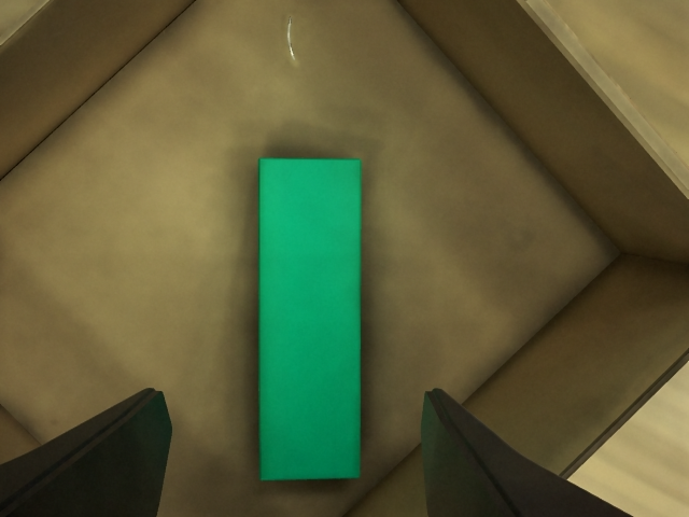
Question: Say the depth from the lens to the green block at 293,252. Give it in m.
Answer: The green block at 293,252 sits about 0.218 m away.

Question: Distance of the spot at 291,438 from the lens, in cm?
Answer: I'd say 22.1 cm.

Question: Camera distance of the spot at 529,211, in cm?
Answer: Roughly 23.8 cm.

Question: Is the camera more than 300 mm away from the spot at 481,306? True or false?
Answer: false

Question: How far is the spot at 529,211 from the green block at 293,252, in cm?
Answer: Close to 7.4 cm.

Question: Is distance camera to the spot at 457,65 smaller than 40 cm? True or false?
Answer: true

